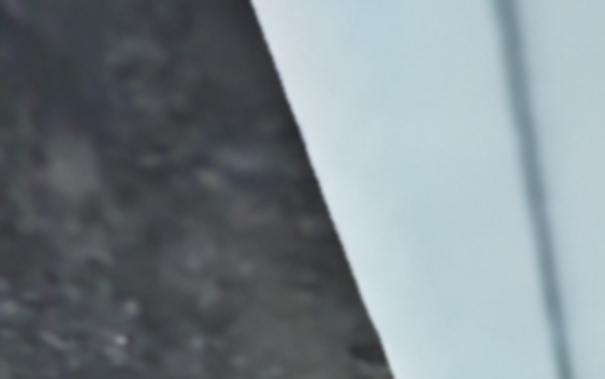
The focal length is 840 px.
**Question:** What depth would a depth sensor at the camera report for the spot at pixel (128,217)? Measure in inches. Roughly is fine. Spell it out.
**Answer:** Six inches.

**Question:** camera to the spot at pixel (240,155) distance pls
Measure in inches. Roughly is fine. Spell it out.
**Answer:** Six inches.

**Question:** Depth of the spot at pixel (335,195) from the viewer? Measure in inches. Roughly is fine. Spell it out.
**Answer:** Six inches.

**Question:** The spot at pixel (188,188) — depth? Measure in inches. Roughly is fine. Spell it out.
**Answer:** Six inches.

**Question:** How far back from the lens is the spot at pixel (353,56)? Measure in inches. Roughly is fine. Spell it out.
**Answer:** Five inches.

